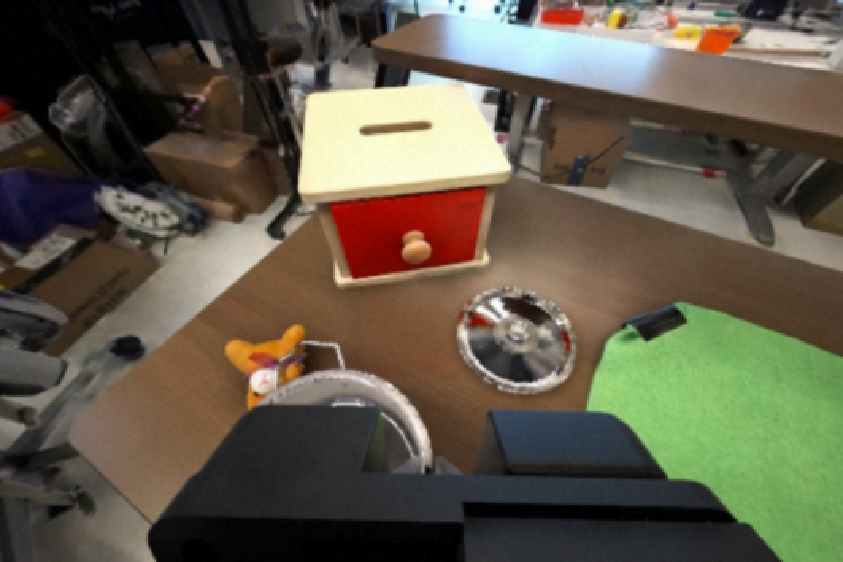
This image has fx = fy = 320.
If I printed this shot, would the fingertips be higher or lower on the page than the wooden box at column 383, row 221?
lower

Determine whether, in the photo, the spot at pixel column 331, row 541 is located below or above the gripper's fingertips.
below

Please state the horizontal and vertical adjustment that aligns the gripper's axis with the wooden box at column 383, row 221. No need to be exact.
3 centimetres left / 9 centimetres up

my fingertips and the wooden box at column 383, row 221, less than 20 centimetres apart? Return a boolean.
true

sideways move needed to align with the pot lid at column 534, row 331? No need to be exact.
9 centimetres right

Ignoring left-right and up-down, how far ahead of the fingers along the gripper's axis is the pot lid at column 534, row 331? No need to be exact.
about 13 centimetres

